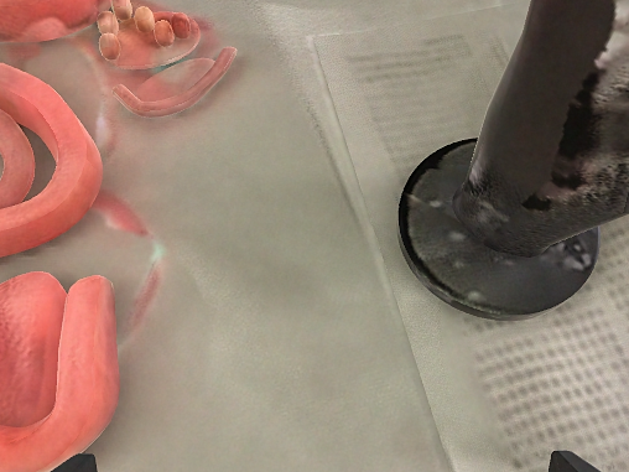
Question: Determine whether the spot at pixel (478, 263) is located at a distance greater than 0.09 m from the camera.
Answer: yep

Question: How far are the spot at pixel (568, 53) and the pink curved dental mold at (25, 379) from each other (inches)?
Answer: 6.2 in

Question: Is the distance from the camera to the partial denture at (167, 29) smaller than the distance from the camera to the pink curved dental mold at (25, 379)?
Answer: nope

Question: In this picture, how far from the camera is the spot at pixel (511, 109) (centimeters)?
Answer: 15.5 cm

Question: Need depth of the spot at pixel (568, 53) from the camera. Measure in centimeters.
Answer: 12.9 cm

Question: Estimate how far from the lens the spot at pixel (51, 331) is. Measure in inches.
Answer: 7.3 in

